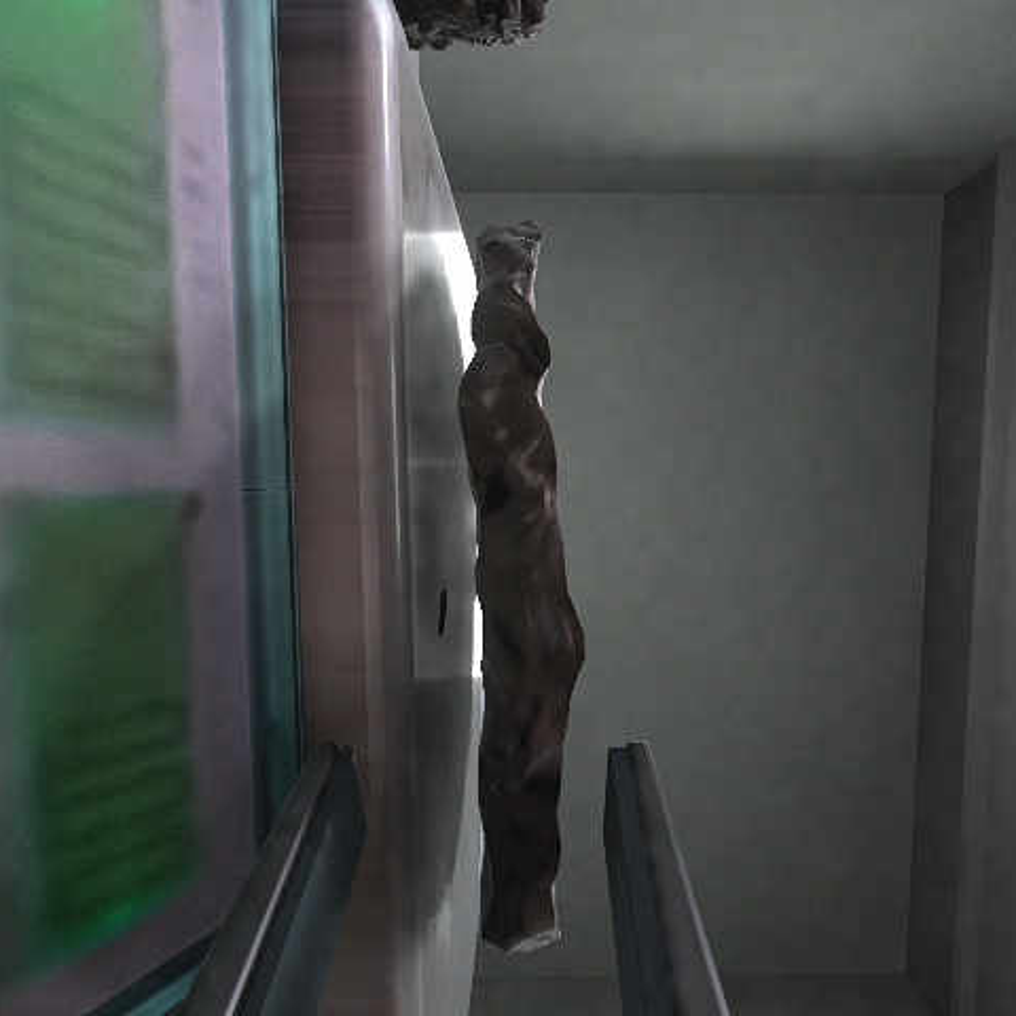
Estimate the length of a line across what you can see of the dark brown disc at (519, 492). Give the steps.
Physical size ≈ 13.8 cm
Opposite edges: (508, 224), (539, 945)
Apparent size = √((539 − 508)² + (945 − 224)²) = 722 px
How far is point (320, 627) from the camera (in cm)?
12.7
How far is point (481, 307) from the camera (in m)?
0.12
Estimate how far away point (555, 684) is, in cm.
9.5
